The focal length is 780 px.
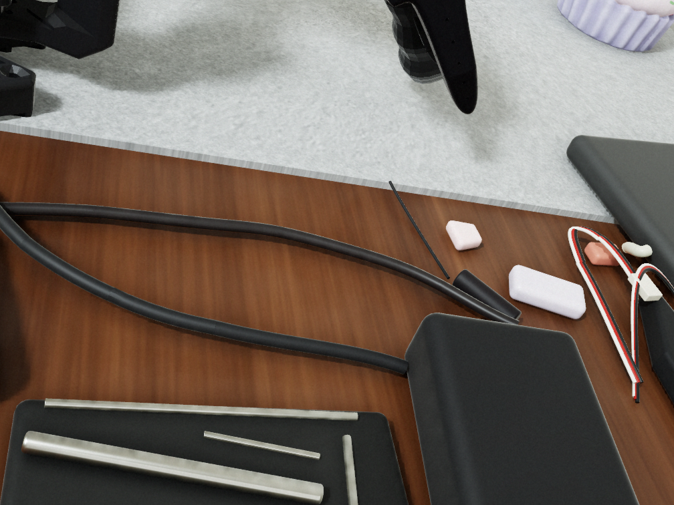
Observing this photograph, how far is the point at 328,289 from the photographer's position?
310mm

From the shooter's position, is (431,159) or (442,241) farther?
(431,159)

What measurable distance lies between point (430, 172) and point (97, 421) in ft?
0.713

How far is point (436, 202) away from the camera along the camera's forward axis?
37.7cm

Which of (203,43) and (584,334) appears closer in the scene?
(584,334)

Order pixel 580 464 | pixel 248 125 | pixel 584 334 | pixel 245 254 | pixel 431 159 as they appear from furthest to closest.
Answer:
pixel 431 159 > pixel 248 125 > pixel 584 334 > pixel 245 254 > pixel 580 464

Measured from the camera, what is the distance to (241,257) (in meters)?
0.308

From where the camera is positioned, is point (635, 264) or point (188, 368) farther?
point (635, 264)

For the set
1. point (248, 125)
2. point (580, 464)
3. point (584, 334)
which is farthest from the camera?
point (248, 125)

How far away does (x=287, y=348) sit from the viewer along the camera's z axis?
271mm

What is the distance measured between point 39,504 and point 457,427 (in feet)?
0.396

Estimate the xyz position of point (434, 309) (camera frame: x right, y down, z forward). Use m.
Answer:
(0.040, 0.023, 0.320)

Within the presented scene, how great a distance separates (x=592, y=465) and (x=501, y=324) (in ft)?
0.193

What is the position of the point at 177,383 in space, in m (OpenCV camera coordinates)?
(-0.052, 0.043, 0.256)

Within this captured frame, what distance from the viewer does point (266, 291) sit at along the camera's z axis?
0.299 m

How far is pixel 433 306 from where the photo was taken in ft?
1.052

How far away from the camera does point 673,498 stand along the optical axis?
0.283 m

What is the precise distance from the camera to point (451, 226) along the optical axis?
356 mm

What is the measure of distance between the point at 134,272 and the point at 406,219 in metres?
0.131

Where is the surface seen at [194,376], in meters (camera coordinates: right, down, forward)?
(-0.047, 0.041, 0.260)

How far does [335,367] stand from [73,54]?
0.175 metres

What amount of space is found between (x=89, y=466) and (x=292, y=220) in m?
0.148

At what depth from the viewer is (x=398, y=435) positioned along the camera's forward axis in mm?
267
